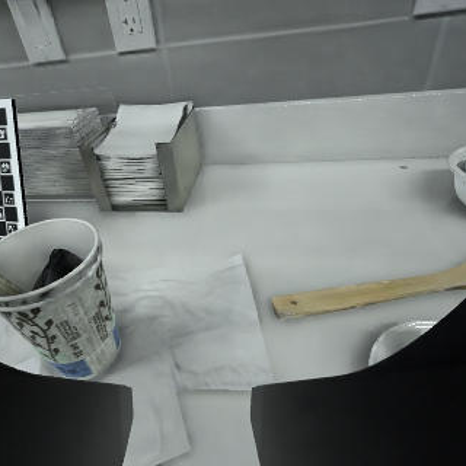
[INFO] distance, fingertips to the paper napkin at (213, 347) (mm): 198
[INFO] lateral correction for the paper cup at (85, 335): left
[INFO] TCP aim correction toward the napkins at (120, 195) (mm): 115 left and 4 up
[INFO] the wooden spoon at (329, 302) lateral displacement from the fingertips (mm): 132 right
[INFO] depth at the napkins at (120, 195) (mm): 495
